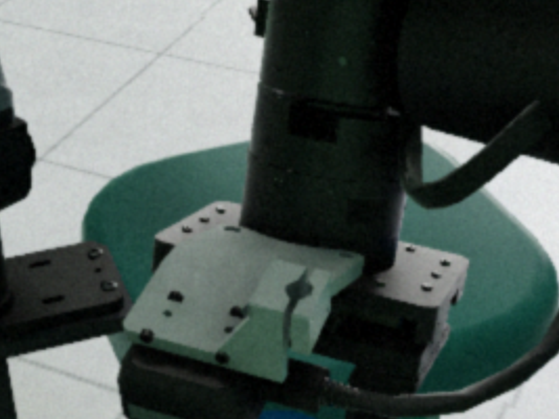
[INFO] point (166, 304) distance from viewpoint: 13 inches
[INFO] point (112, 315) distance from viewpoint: 28 inches
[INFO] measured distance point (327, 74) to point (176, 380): 4 inches
